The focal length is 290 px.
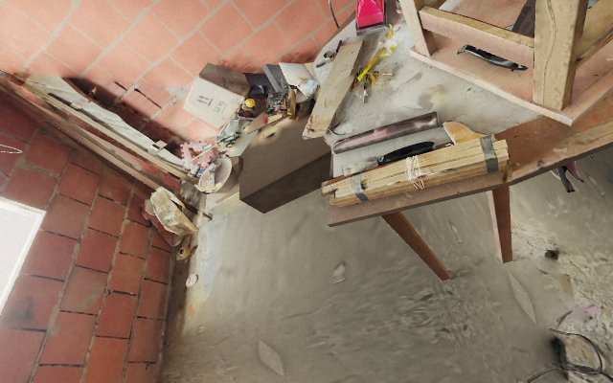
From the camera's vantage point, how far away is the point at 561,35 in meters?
0.366

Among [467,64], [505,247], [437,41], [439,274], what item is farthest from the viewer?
[439,274]

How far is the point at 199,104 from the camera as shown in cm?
180.0

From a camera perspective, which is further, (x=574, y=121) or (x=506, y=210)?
(x=506, y=210)

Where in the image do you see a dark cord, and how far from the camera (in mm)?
[595,371], 904 mm

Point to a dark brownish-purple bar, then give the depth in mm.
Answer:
(377, 135), 641 mm

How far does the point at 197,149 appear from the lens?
2.227 meters

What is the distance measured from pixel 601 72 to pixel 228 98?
5.488ft

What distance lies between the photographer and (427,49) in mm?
645

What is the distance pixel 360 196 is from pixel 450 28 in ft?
1.159

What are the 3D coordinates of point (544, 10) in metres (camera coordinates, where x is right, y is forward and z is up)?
(0.293, 0.357, 0.223)

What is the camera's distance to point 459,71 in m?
0.602

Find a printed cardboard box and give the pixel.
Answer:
(215, 96)

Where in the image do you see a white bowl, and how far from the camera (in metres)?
[215,174], 2.107 metres

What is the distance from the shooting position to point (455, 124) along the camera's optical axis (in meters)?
0.557

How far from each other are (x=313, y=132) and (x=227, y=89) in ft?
4.032

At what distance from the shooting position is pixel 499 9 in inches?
24.38

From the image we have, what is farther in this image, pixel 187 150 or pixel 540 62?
pixel 187 150

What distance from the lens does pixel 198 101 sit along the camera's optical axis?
179.5 centimetres

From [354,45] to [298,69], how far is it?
1.002 metres

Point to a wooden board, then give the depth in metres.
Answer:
(330, 99), 0.793 metres

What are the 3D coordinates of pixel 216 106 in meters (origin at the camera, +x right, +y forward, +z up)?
(-0.557, 1.804, 0.527)
